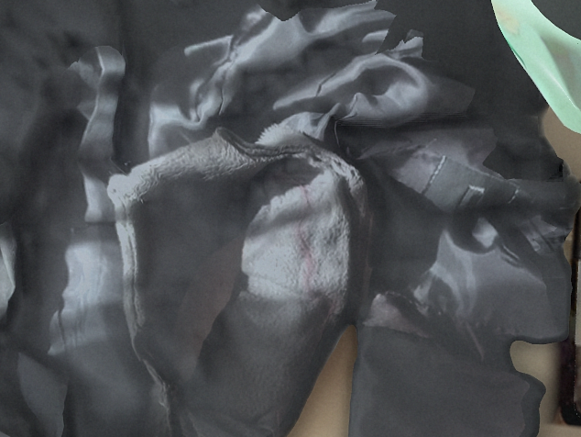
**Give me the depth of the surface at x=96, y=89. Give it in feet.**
4.3 ft.

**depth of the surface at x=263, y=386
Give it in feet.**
4.2 ft.

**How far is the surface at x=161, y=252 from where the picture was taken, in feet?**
4.2 ft.

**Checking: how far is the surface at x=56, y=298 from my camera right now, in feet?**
4.2 ft.

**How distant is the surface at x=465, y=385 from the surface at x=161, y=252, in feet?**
0.7 ft.

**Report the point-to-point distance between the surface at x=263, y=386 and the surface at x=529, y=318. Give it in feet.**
0.6 ft.

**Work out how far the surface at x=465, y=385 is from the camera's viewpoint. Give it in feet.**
4.3 ft.

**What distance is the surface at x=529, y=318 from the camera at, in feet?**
4.4 ft.

